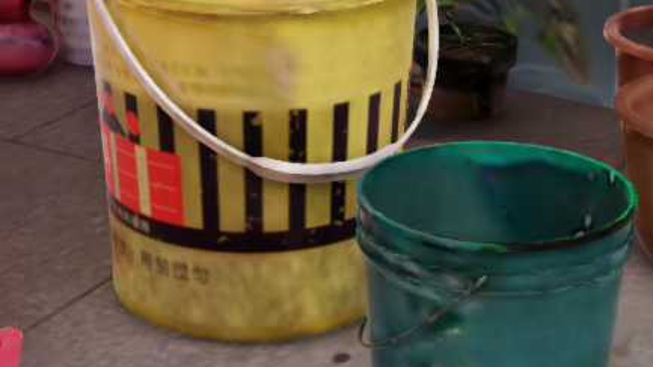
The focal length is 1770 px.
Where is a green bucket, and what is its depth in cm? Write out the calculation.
Position in the image: (546, 255)
Endpoints: (366, 307), (617, 307)
Size in pixels = 617 - 366 = 251 px
Real size ≈ 19.0 cm
Distance from the camera = focal length × real size / size in pixels = 1770 × 19.0 / 251 = 134.0 cm
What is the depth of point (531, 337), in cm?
129.2
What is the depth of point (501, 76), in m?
2.006
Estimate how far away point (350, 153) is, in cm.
148.3
